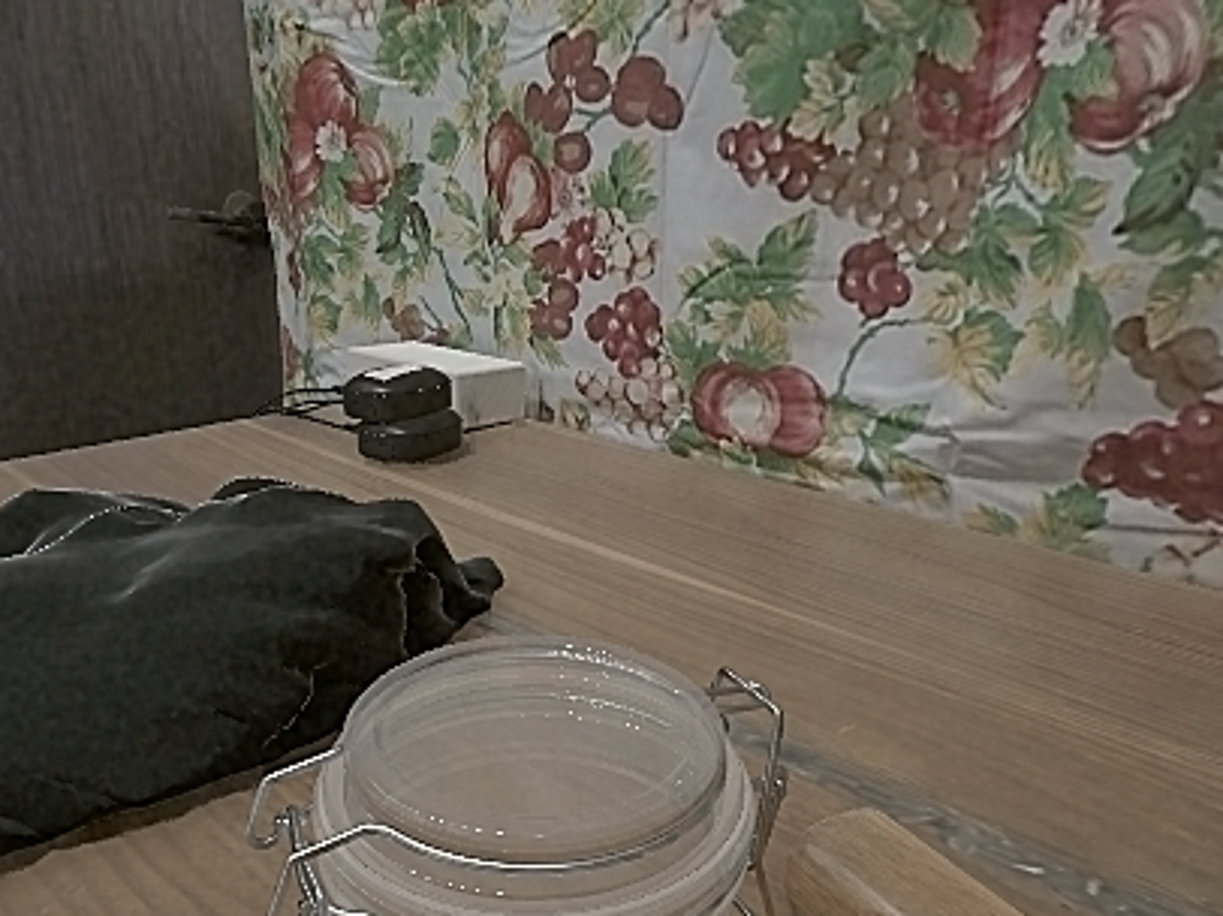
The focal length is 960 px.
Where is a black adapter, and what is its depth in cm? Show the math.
Position in the image: (414, 387)
Opposite edges: (343, 393), (451, 393)
Apparent size = 451 - 343 = 108 px
Actual size ≈ 7.1 cm
Distance = focal length × actual size / apparent size = 960 × 7.1 / 108 = 63.1 cm
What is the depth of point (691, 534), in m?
0.518
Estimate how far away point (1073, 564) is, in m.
0.485
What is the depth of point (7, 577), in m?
0.308
